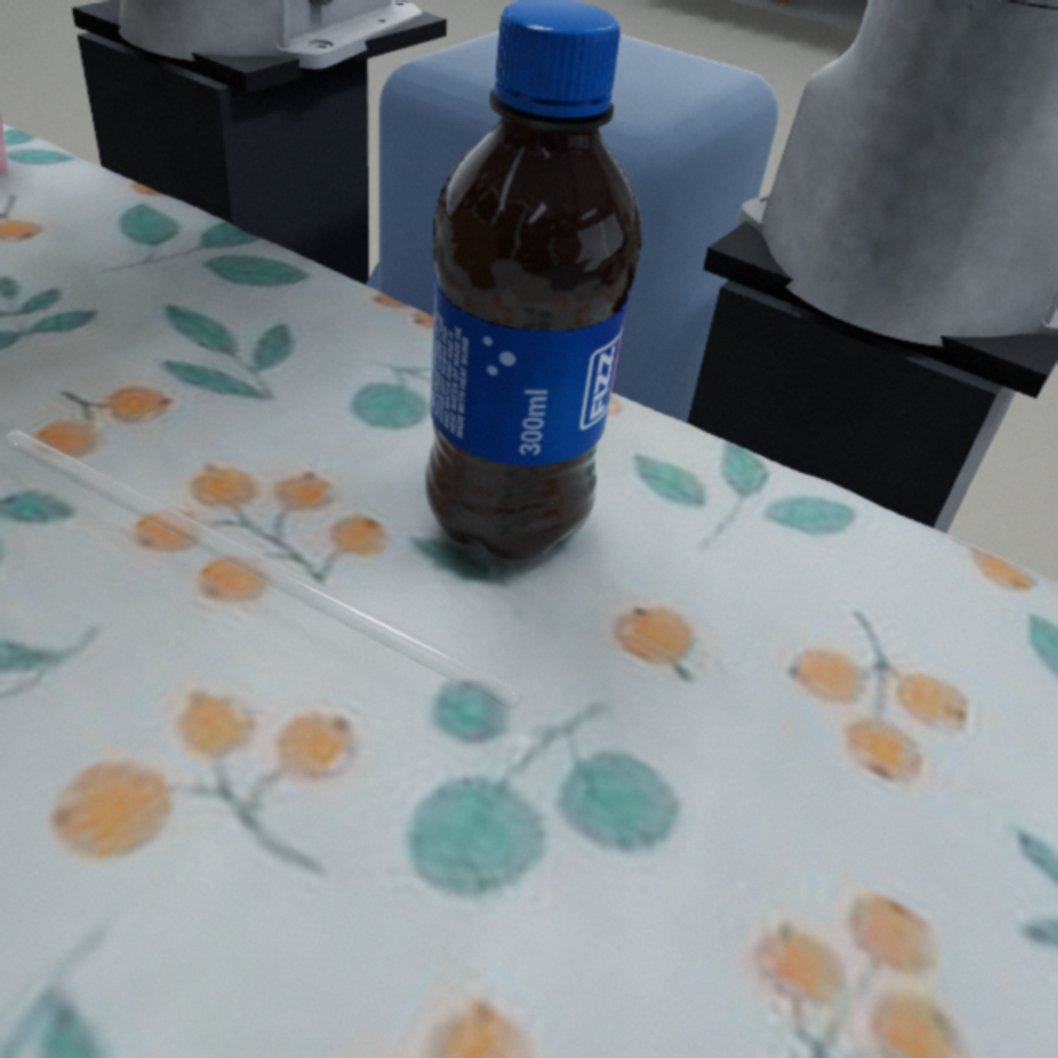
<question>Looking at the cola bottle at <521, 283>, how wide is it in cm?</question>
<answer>~5.4 cm</answer>
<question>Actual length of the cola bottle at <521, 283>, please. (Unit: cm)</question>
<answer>~13.2 cm</answer>
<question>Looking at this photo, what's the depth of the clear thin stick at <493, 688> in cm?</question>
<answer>~28.8 cm</answer>
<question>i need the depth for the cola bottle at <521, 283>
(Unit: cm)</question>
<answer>~26.1 cm</answer>
